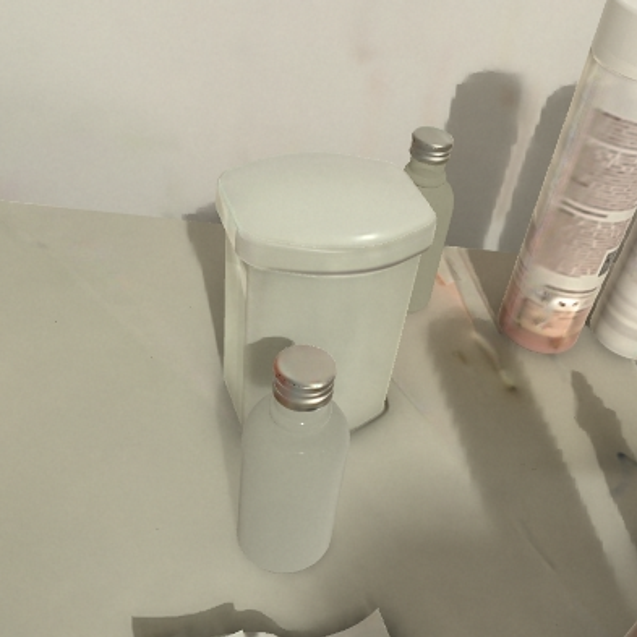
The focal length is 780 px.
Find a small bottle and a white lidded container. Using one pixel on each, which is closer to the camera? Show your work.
Small bottle: at (286, 461), depth ≈ 26.3 cm
White lidded container: at (388, 222), depth ≈ 29.9 cm
Compare the depths: 26.3 < 29.9
Closer: small bottle
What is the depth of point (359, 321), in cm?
31.4
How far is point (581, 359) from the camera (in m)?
0.443
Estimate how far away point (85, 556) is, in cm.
30.0
